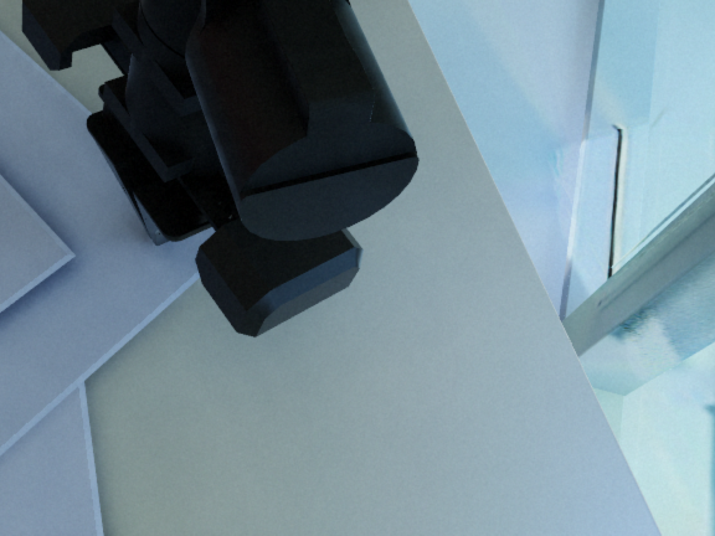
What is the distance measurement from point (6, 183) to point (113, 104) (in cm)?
11.1

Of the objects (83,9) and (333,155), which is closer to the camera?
(333,155)

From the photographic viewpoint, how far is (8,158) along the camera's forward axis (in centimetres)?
45.9

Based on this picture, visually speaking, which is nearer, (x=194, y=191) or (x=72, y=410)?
(x=194, y=191)

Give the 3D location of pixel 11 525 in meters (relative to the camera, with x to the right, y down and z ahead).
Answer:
(-0.152, 0.113, 0.389)

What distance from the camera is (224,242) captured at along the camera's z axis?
0.349 meters

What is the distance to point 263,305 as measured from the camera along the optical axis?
13.55 inches

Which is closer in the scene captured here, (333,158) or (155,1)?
(333,158)

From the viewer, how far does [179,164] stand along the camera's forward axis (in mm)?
354

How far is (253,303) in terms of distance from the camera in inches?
13.51

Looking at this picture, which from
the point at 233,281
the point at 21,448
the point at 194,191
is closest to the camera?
the point at 233,281

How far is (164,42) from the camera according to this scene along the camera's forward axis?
0.315 m

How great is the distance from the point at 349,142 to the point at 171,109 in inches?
4.39

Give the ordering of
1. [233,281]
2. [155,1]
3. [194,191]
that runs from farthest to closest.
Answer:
1. [194,191]
2. [233,281]
3. [155,1]

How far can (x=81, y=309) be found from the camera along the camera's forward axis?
0.433 meters

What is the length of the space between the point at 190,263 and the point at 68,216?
6.7 cm

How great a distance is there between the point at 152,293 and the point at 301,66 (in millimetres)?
233

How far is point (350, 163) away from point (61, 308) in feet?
0.745

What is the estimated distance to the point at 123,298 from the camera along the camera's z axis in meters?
0.439

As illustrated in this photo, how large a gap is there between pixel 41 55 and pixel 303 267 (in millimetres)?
160

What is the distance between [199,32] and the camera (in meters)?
0.270

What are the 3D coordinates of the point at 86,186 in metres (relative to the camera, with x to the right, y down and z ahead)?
(-0.141, -0.042, 0.461)

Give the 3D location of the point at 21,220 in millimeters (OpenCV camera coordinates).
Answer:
(-166, -24, 436)
